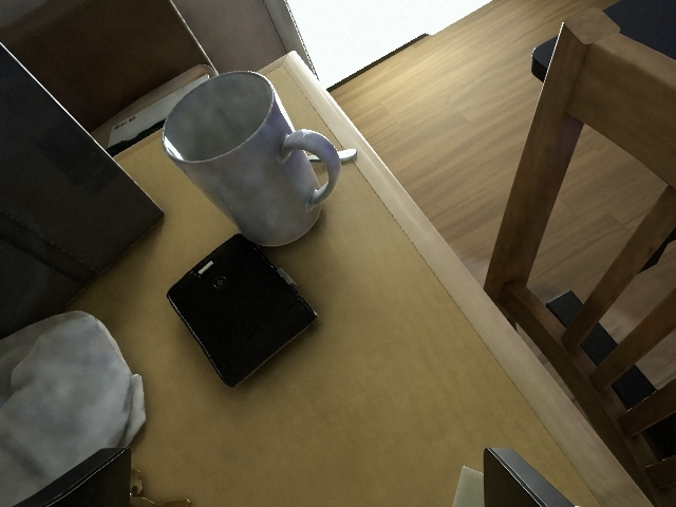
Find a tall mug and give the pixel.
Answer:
(240,143)

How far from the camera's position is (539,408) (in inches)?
11.37

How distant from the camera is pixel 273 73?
1.778 feet

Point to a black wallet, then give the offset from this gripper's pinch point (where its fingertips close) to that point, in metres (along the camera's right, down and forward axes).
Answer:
(247, 308), offset (-0.061, -0.016, 0.231)

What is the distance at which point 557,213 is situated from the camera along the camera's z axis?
1.198 m

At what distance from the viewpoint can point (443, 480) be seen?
285 mm

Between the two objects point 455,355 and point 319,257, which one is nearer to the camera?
point 455,355

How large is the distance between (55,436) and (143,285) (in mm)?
143

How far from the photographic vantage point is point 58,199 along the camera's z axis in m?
0.389

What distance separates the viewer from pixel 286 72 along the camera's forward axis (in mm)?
535

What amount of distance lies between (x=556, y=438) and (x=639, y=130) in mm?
200

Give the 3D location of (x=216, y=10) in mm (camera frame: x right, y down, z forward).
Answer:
(-315, -628, 1211)

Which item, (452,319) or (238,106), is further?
(238,106)

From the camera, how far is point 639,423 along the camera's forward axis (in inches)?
16.50

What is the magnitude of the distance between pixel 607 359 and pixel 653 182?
0.943m

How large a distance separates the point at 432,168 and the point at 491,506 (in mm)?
1340

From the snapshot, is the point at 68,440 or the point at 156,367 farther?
the point at 156,367

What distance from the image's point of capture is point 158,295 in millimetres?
425

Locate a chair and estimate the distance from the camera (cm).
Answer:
(622, 87), 29.6 cm

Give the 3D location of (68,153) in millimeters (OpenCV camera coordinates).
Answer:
(-215, -79, 374)
